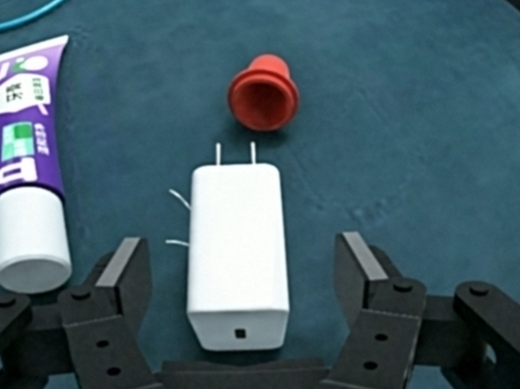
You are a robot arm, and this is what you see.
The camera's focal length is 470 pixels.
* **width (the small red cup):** 3.2 centimetres
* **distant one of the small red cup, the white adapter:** the small red cup
